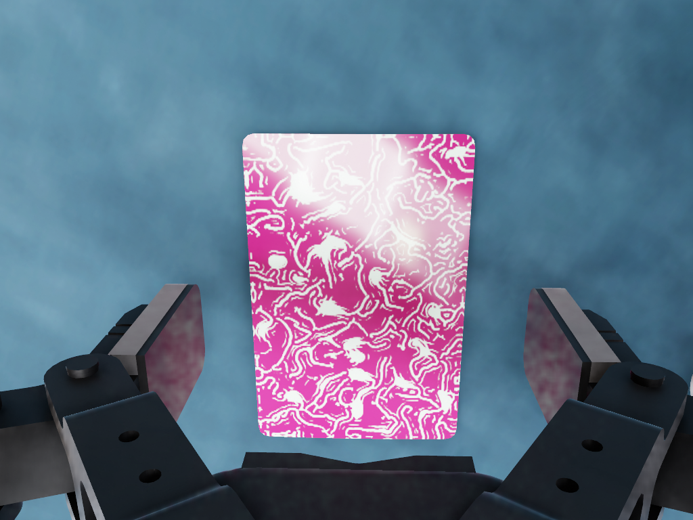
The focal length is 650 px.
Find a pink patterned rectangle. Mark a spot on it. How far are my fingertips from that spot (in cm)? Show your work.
Where the fingertips would meet: pixel (363, 319), depth ≈ 15.3 cm
Pink patterned rectangle: pixel (322, 305), depth ≈ 17.0 cm
Ahead = object depth − fingertip depth = 17.0 − 15.3 = 1.7 cm
Right of the fingertips ≈ -1.0 cm
Down from the fingertips ≈ -0.2 cm
Straight-line distance = √(ahead² + right² + down²) = √(1.7² + (-1.0)² + (-0.2)²) = 2.0 cm
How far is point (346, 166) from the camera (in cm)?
15.7
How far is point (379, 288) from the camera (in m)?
0.168
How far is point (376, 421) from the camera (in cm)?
18.2
